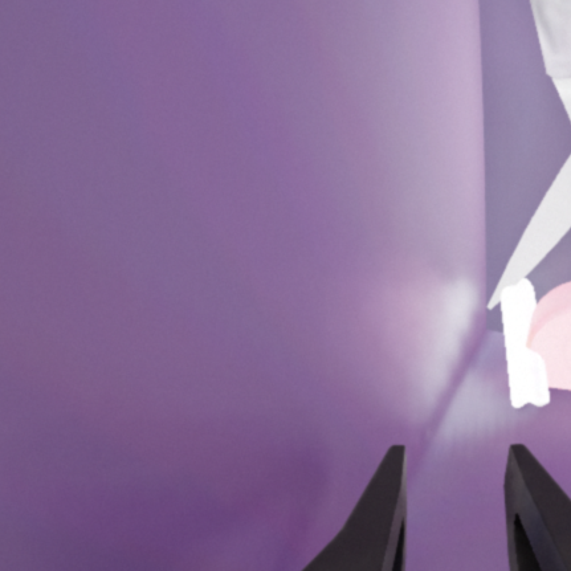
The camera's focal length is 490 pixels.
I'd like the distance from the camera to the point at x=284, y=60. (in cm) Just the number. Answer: 7.2
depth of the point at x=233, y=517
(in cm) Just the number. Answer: 7.9
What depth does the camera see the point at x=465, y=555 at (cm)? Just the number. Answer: 11.7
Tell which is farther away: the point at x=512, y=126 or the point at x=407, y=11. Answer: point at x=512, y=126
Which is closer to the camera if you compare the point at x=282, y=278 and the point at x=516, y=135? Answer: point at x=282, y=278
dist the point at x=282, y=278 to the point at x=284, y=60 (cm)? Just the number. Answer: 3.5
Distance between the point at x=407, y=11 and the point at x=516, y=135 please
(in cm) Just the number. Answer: 7.3
